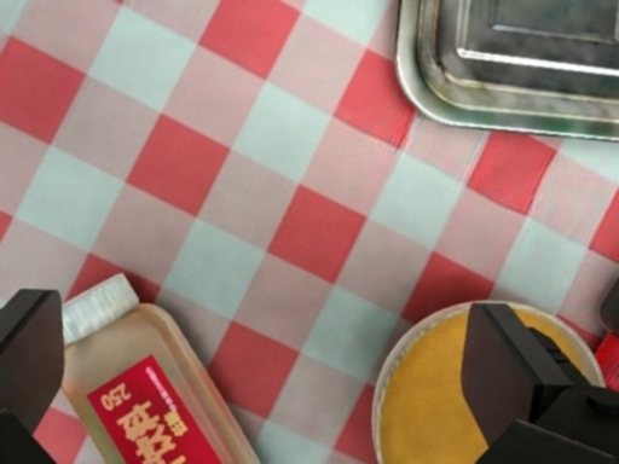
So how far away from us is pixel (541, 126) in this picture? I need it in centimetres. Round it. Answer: Roughly 36 cm
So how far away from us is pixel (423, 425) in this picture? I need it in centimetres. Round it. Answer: Roughly 34 cm
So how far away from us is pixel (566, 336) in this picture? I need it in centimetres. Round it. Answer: Roughly 34 cm
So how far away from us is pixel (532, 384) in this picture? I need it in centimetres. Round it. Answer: Roughly 11 cm
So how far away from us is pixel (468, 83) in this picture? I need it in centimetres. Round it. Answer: Roughly 37 cm
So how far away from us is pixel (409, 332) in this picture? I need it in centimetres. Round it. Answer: Roughly 33 cm
